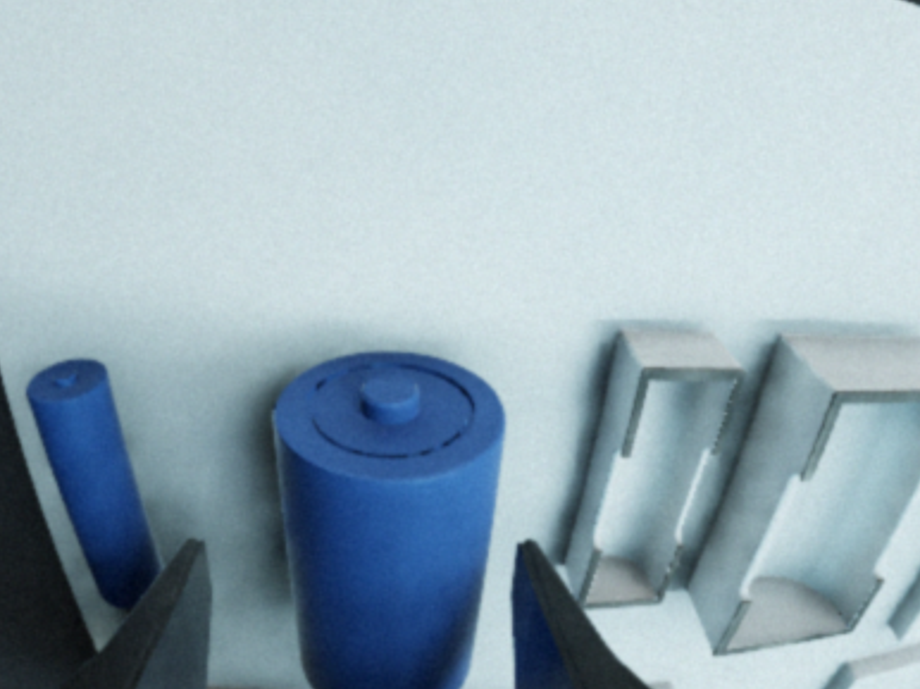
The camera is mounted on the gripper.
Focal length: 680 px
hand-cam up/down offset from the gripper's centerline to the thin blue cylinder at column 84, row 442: 0.8 inches up
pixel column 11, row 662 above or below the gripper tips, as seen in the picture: below
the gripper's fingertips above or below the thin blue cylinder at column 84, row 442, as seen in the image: below
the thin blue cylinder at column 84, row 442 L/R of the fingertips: left
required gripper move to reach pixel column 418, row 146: 0.3 inches right / 2.5 inches up / 0.4 inches forward
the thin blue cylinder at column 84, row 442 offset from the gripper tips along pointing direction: 0.2 inches
